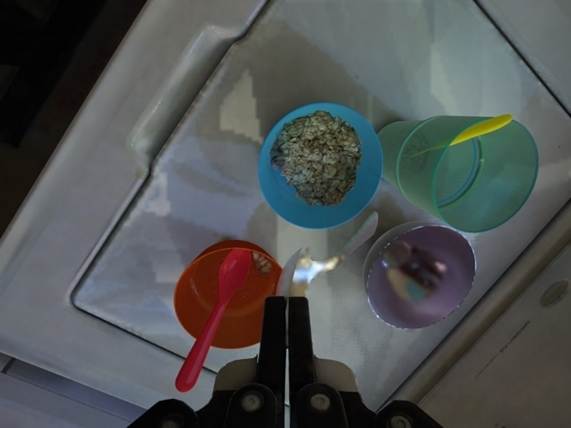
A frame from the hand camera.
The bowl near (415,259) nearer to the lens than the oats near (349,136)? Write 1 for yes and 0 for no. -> 0
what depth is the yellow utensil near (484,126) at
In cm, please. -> 23.1 cm
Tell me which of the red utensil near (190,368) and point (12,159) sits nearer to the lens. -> the red utensil near (190,368)
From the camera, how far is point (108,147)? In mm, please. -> 353 mm
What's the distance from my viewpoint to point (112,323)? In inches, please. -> 16.3 in
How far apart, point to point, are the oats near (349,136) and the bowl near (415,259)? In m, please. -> 0.181 m
